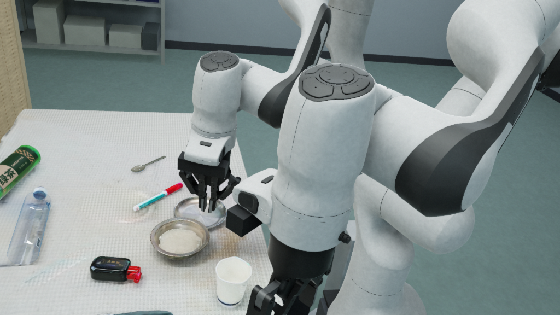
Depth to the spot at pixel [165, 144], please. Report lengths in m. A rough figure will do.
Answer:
approx. 1.47 meters
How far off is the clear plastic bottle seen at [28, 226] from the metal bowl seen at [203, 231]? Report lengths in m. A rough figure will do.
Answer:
approx. 0.38 meters
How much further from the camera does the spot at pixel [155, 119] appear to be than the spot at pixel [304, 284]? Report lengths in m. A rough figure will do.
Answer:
approx. 1.09 meters
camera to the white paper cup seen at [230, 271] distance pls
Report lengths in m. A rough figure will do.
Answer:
approx. 0.97 meters
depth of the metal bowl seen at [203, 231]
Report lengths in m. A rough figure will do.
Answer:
approx. 1.08 meters
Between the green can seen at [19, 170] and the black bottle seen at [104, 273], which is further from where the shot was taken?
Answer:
the green can
